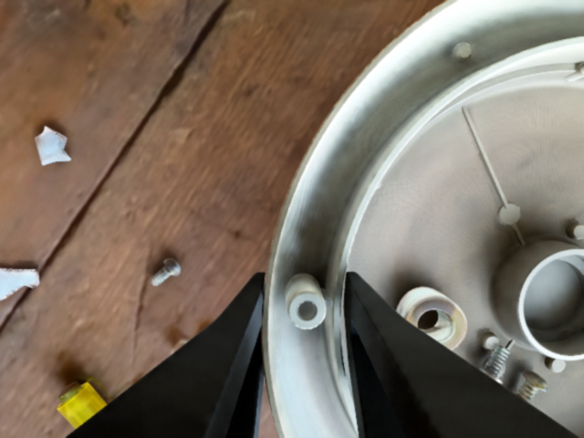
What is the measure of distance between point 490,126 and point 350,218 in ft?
0.208

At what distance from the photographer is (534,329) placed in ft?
0.442

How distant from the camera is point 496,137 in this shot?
0.130 meters

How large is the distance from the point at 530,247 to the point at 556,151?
34 mm

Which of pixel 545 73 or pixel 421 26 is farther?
pixel 545 73

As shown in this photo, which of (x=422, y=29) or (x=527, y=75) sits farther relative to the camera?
(x=527, y=75)

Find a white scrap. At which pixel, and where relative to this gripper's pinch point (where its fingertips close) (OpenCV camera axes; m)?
[9, 276], offset (-0.129, 0.004, 0.052)

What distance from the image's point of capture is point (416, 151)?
12.9 centimetres

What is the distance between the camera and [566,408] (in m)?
0.139

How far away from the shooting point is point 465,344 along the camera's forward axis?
0.445 ft

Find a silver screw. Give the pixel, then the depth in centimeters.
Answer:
(173, 268), 16.7 centimeters

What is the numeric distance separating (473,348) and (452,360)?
8.2 centimetres

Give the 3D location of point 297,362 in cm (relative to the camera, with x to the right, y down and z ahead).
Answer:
(0.2, 4.5, 12.0)

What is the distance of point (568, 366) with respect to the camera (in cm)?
13.8

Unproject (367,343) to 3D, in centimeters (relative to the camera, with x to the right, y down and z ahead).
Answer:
(1.7, 2.8, 8.5)

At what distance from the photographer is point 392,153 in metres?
0.104

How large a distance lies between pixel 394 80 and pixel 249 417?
100 mm

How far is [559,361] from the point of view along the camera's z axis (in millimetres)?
134
